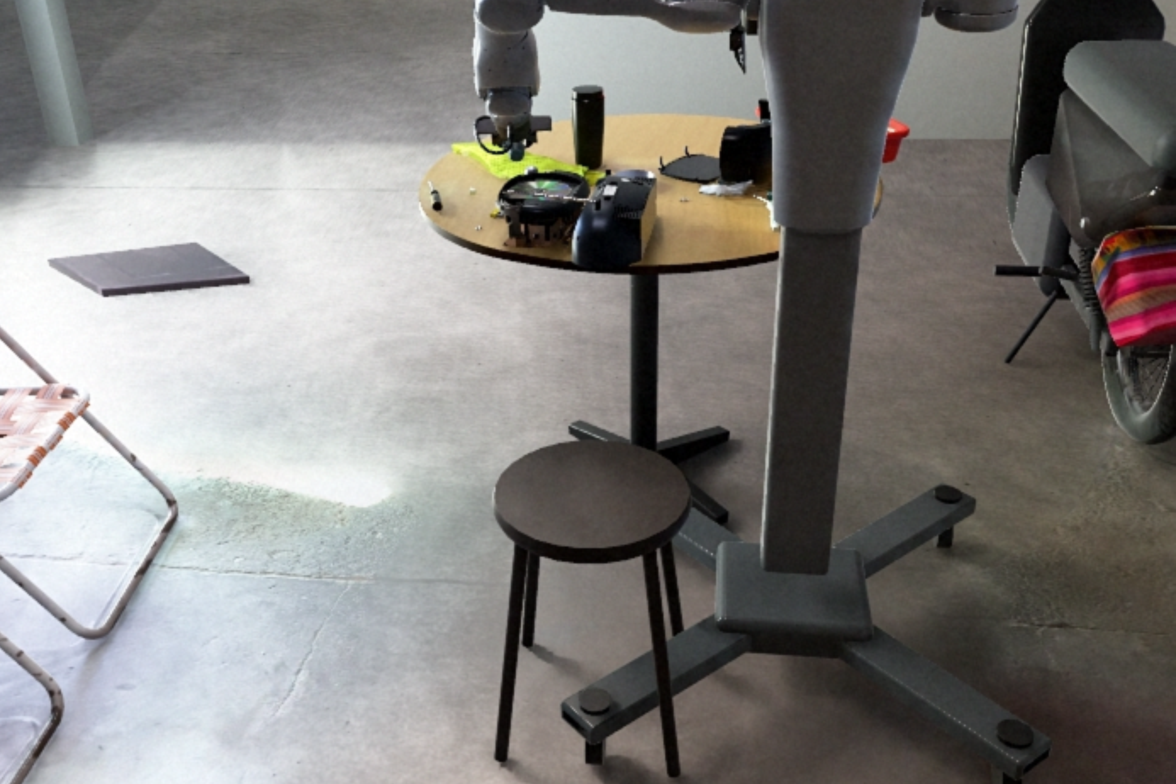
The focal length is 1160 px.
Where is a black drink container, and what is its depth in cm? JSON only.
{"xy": [588, 138], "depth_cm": 247.2}
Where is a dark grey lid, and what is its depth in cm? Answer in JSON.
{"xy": [686, 165], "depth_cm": 248.8}
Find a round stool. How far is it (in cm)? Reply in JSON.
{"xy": [594, 504], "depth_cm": 187.6}
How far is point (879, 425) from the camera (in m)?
2.965
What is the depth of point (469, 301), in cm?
375.4
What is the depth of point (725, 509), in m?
2.615
